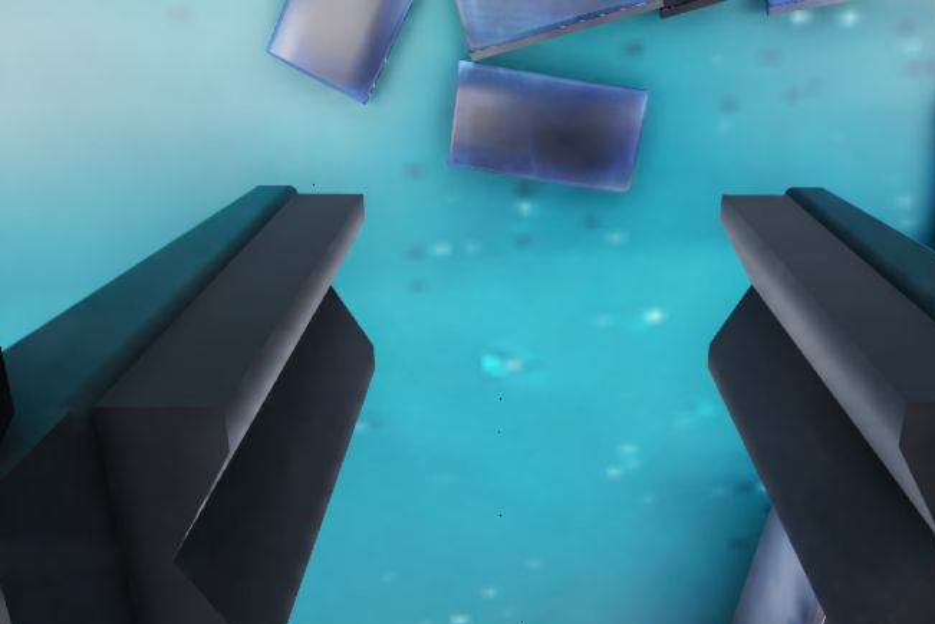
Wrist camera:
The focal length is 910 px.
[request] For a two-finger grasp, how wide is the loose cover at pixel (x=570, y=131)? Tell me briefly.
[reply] Just about 1.5 cm.
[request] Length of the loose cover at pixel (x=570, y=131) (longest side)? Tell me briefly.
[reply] Best guess, 2.8 cm.
